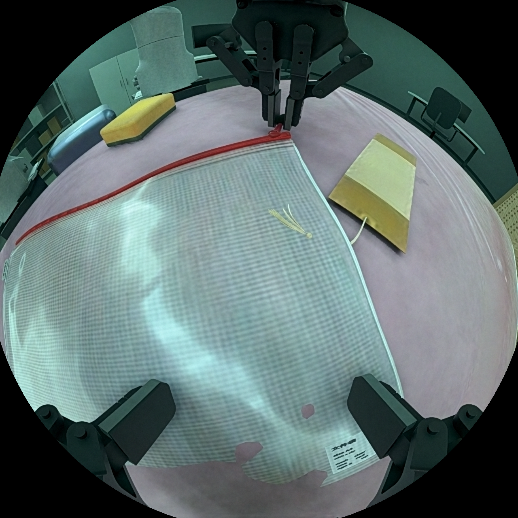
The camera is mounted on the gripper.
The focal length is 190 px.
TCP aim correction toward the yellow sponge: 14.9 centimeters to the left; 21.9 centimeters up.
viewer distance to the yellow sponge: 14.5 centimeters.
